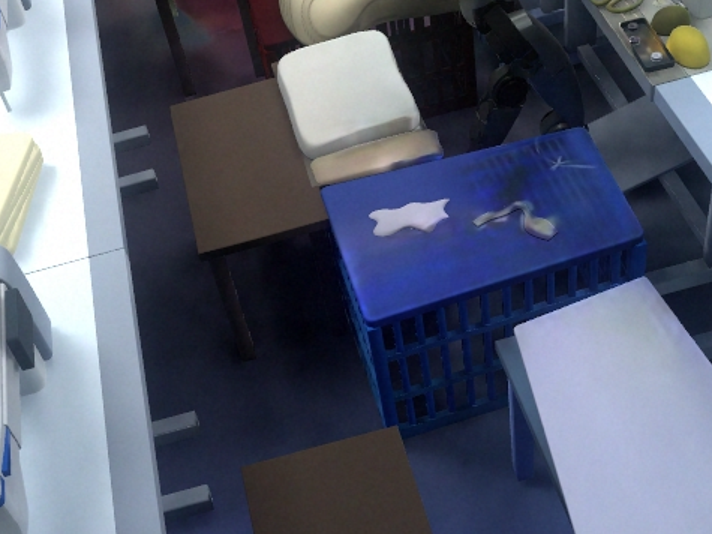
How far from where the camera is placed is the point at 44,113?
247.8 centimetres

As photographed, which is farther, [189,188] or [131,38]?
[131,38]

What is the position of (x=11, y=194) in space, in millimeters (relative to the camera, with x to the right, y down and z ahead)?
(-685, -145, 2180)

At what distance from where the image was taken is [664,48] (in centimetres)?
229.9

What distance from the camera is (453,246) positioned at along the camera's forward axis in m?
2.44

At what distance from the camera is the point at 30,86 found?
255.9 cm

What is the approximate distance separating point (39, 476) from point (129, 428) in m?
0.17

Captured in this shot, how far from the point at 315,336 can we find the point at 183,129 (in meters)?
0.64

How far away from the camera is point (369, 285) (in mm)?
2394

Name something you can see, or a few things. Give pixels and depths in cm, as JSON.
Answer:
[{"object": "blue plastic basket", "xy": [451, 263], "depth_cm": 240.6}, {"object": "beige rounded block", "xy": [394, 146], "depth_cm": 268.6}, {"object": "tray", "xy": [648, 32], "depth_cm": 235.5}, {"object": "white scrap", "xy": [433, 213], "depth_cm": 251.1}, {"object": "white seat cushion", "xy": [347, 95], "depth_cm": 280.1}]

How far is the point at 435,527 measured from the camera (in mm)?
2469

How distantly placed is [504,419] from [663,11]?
0.97m

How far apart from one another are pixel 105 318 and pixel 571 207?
1.06m

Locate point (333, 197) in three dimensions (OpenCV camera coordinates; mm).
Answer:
(-53, -162, 2604)

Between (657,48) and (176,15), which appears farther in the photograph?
(176,15)

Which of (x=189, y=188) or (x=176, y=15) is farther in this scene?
(x=176, y=15)

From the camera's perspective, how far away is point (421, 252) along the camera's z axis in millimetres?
2440

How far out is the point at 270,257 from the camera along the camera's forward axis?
10.275 feet
